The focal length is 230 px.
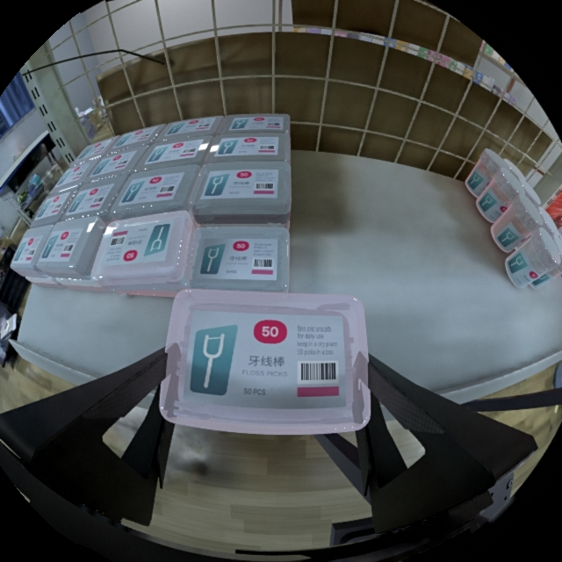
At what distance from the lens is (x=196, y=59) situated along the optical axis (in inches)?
6.83

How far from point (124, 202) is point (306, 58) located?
0.25 metres

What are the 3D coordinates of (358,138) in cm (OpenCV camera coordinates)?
(11.1, -20.3, 27.4)

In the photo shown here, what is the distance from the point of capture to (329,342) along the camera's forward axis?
8.5 cm

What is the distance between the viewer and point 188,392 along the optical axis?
7.4 centimetres

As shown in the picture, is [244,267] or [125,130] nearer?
[244,267]

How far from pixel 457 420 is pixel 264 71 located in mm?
333

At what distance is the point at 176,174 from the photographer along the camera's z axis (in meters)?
0.18

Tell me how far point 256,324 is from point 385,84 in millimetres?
317

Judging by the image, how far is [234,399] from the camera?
7.4 cm

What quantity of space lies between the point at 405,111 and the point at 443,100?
0.206 ft

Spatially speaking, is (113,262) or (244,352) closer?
(244,352)

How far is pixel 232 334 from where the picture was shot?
85 millimetres

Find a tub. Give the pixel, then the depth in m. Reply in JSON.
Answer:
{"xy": [522, 202], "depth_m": 0.163}

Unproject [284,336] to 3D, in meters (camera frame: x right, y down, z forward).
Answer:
(0.001, 0.021, 0.086)

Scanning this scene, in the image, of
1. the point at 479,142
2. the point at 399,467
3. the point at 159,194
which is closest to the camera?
the point at 399,467

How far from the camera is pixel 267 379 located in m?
0.08

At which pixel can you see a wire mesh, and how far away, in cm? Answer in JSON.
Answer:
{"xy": [279, 75], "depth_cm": 19.0}

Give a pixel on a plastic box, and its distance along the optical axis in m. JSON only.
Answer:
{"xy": [270, 363], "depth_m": 0.081}

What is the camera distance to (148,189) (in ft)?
0.57
